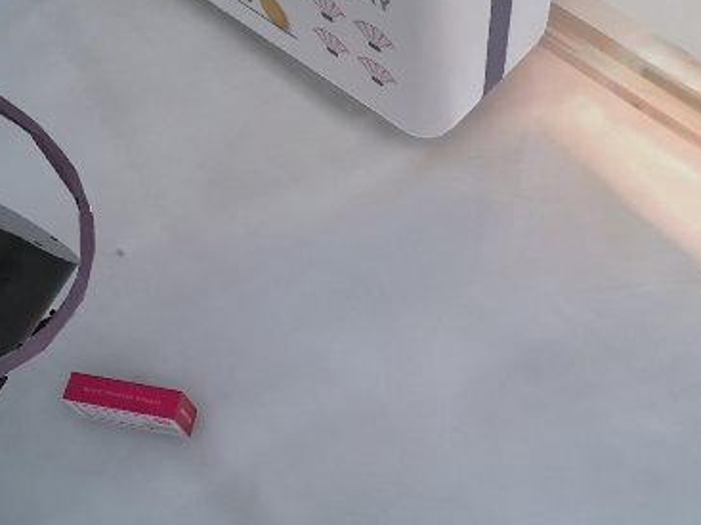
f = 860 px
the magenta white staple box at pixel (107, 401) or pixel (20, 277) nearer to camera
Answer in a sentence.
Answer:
Between the magenta white staple box at pixel (107, 401) and pixel (20, 277), the one more in the foreground is pixel (20, 277).
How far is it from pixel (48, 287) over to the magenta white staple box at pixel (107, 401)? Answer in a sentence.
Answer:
The straight-line distance between pixel (48, 287) and the magenta white staple box at pixel (107, 401) is 12.5 cm.
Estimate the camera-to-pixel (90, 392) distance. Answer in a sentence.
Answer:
The z-distance from the camera to pixel (90, 392) is 47.6 cm.
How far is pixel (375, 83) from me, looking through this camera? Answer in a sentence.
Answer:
The distance between the lens and pixel (375, 83) is 54.4 cm.
